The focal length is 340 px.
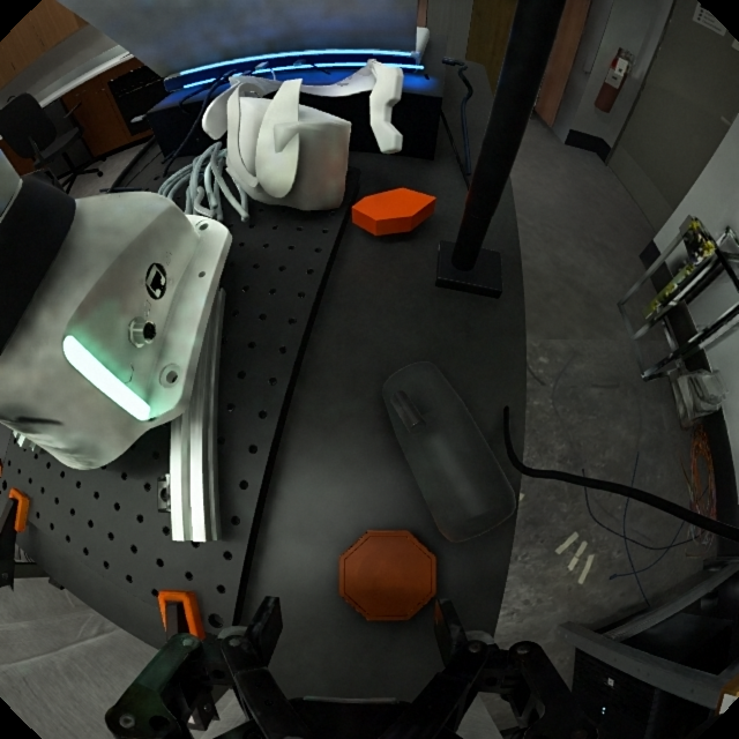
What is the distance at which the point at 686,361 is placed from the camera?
1.175m

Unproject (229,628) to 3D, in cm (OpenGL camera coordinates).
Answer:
(-6.0, -11.2, -10.8)

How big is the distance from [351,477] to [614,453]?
4.188 ft

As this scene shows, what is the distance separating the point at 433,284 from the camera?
29.1cm

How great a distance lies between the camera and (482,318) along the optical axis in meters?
0.277

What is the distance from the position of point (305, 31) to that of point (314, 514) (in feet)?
1.730

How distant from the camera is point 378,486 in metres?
0.224

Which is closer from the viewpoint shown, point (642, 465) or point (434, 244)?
point (434, 244)

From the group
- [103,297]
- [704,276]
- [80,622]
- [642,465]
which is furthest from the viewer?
[642,465]

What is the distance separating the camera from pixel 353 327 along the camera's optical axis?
27.3 cm

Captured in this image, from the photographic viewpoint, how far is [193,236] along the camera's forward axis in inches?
8.47

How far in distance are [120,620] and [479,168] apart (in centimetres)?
43.3

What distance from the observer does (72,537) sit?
18.1 cm

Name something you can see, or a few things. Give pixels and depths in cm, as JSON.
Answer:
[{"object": "coiled grey cable", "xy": [185, 174], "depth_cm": 34.0}, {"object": "white vr headset", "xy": [303, 139], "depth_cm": 22.8}, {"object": "dark grey rounded block", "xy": [424, 416], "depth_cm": 19.4}]

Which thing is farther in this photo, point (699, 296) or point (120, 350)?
point (699, 296)

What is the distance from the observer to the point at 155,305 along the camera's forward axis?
18.0 cm

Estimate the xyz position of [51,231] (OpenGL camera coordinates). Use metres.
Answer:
(-0.143, 0.062, -0.096)

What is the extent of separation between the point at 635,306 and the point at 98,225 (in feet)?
6.245
